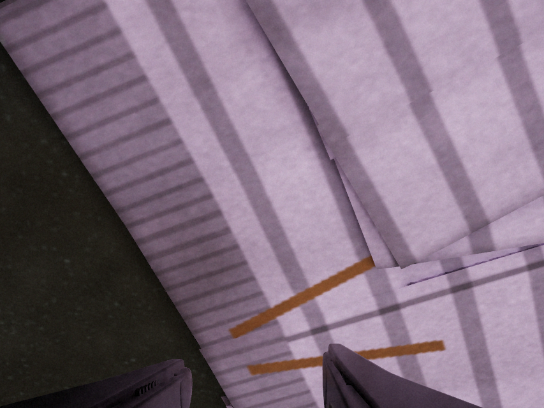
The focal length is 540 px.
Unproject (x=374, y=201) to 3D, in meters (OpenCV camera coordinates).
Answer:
(0.032, -0.001, 0.166)

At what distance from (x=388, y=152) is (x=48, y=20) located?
0.327 feet

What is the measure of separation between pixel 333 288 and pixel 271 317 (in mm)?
25

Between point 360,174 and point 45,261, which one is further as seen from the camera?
point 45,261

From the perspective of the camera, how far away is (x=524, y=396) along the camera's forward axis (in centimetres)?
21.2

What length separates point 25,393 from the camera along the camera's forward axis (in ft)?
0.745

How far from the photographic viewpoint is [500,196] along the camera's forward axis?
16.5 cm

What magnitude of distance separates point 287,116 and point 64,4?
6.7 cm

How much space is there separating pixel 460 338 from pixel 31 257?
156 mm

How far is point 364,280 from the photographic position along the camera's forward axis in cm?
18.9

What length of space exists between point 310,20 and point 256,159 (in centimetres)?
4.7

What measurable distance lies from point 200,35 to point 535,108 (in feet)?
0.313

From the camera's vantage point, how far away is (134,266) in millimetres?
195

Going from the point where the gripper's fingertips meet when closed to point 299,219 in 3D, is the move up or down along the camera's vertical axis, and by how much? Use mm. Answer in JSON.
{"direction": "up", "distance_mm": 32}

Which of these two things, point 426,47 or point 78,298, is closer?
point 426,47

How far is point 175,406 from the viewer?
109mm

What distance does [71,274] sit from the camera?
0.196m

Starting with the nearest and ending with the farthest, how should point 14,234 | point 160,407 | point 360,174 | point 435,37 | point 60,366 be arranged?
point 160,407, point 435,37, point 360,174, point 14,234, point 60,366

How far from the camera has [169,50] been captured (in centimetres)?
15.1

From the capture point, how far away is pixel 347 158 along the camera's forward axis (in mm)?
159

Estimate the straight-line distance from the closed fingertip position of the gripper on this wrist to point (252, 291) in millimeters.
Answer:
70

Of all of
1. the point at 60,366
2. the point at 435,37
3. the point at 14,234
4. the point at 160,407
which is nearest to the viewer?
the point at 160,407

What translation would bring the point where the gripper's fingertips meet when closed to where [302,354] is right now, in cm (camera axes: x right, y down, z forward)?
(1.3, 1.9, 8.0)

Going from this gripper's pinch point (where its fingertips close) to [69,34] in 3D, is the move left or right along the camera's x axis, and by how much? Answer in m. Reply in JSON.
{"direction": "left", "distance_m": 0.052}

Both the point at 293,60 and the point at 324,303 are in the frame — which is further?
the point at 324,303

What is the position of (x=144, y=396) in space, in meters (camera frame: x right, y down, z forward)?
(-0.020, 0.031, 0.087)

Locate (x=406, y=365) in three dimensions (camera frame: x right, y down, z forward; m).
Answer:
(0.051, 0.061, 0.205)
